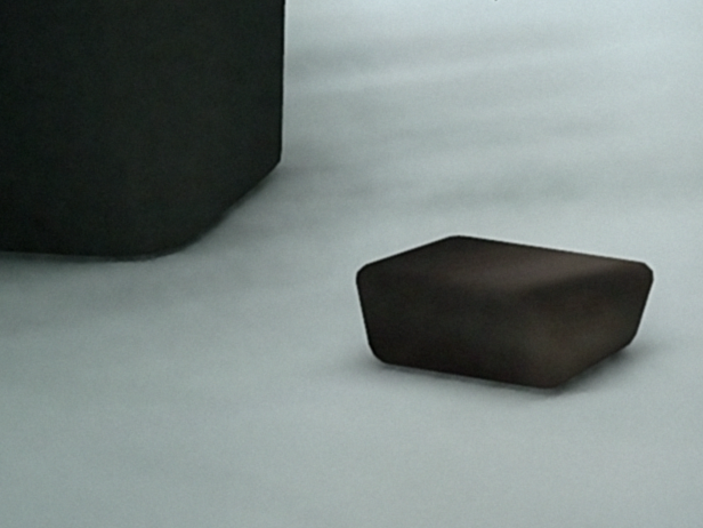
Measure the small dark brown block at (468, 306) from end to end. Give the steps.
Physical size ≈ 7.3 cm
Endpoints: (357, 290), (636, 331)
Size in pixels = √((636 - 357)² + (331 - 290)²) = 282 px
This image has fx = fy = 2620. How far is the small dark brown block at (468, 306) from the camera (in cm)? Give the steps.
Distance = focal length × physical size / size in pixels = 2620 × 7.3 / 282 = 67.8 cm
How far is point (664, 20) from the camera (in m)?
1.068
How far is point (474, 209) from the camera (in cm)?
81.5
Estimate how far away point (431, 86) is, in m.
0.971
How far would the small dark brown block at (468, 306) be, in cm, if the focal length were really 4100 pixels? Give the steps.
Distance = focal length × physical size / size in pixels = 4100 × 7.3 / 282 = 106.1 cm
